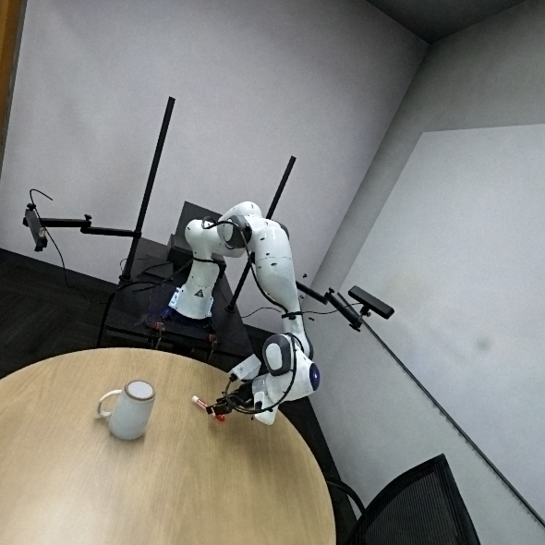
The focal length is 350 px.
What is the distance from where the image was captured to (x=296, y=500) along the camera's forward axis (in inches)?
33.56

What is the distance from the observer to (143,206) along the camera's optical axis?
1.514 metres

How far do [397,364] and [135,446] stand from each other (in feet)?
4.666

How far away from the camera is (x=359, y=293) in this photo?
4.083ft

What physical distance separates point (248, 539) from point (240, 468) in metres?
0.184

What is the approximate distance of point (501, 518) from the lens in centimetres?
109.3

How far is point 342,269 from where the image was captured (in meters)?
2.787

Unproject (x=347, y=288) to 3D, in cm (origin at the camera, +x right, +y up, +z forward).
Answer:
(55.8, -13.2, 256.7)

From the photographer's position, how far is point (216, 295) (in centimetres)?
189.5

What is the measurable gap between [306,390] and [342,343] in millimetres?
1599

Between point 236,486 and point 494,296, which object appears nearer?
point 236,486

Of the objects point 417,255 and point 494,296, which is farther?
point 417,255

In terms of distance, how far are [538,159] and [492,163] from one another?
23.2 centimetres

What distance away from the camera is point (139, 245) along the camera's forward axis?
6.989ft

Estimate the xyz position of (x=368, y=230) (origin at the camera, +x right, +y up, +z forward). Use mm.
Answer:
(714, 300, 2626)

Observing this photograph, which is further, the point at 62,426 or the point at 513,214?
the point at 513,214

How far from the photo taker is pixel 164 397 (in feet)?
3.308
